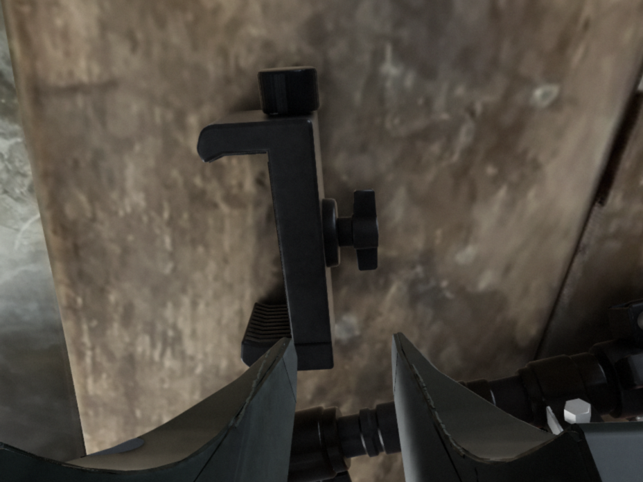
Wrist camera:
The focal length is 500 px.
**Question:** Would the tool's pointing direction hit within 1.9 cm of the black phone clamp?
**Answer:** nope

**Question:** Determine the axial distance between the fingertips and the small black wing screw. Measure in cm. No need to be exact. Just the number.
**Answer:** 4

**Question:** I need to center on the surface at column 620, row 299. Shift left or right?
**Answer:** right

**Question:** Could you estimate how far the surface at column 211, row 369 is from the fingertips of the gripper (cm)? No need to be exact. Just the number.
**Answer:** 9

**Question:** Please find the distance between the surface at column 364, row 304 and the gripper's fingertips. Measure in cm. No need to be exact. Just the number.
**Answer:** 6

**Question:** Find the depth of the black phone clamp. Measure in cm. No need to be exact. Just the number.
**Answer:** 14

